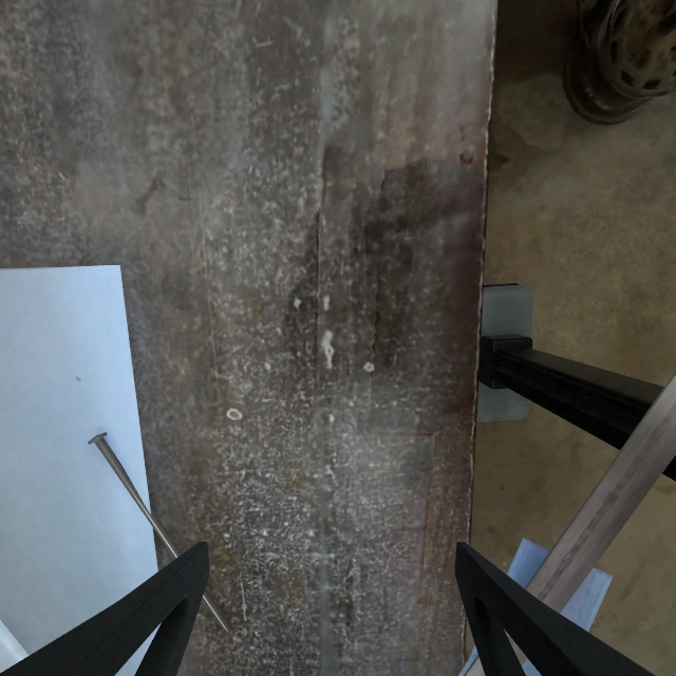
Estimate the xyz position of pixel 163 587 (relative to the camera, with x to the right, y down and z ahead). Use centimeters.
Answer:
(-4.7, 6.7, 7.9)

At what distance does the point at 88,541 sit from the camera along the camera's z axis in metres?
0.187

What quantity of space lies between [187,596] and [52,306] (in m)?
0.166

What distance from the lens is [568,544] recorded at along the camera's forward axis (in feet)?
0.616

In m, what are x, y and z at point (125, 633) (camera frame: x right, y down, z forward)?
(-0.048, 0.067, 0.066)

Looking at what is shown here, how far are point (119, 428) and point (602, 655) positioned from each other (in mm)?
212

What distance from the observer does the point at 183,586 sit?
8.8cm

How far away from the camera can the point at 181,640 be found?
87 mm

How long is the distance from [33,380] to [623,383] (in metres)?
0.805

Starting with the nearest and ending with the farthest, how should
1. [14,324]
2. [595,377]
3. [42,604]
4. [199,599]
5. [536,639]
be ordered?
1. [536,639]
2. [199,599]
3. [14,324]
4. [42,604]
5. [595,377]

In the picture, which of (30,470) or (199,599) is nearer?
(199,599)

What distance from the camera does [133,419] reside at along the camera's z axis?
16.9cm

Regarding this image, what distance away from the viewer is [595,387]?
1.817 ft

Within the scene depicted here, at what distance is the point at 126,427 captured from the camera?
0.170m

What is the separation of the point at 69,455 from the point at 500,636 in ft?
0.756

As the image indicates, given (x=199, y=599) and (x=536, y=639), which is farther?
(x=199, y=599)

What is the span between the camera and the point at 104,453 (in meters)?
0.170
